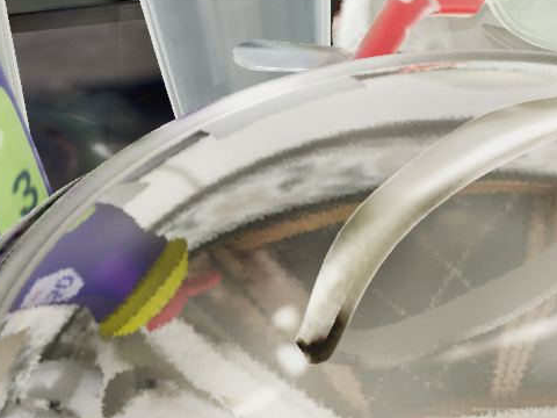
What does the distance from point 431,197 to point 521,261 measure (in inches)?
1.16

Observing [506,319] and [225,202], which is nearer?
[506,319]

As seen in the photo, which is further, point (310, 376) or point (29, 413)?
point (29, 413)

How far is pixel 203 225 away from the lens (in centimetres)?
24.9

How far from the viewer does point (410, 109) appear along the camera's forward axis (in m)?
0.272

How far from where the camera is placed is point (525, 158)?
0.248 m

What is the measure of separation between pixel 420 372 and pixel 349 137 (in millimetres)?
75

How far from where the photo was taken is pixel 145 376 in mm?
221

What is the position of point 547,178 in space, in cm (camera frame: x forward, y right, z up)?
(24.1, 5.6, 0.6)

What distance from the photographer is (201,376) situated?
0.217 meters

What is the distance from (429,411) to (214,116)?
0.462ft

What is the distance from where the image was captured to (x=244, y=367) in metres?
0.215

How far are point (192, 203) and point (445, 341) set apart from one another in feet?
0.241

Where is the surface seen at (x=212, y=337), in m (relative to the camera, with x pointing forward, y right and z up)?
(0.222, -0.012, -0.024)

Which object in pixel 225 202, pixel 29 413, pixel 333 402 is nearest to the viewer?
pixel 333 402

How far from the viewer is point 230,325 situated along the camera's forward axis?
0.732 feet

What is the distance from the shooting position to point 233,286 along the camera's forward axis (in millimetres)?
231

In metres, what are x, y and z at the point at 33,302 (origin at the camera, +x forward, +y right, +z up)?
(0.258, -0.053, -0.020)

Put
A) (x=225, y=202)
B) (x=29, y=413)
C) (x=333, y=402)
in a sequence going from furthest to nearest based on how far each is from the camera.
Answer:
(x=225, y=202) → (x=29, y=413) → (x=333, y=402)

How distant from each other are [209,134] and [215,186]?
1.32 inches

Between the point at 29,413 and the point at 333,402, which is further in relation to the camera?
the point at 29,413

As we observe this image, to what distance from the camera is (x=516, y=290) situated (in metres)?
0.216

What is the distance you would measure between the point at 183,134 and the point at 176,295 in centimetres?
8.5
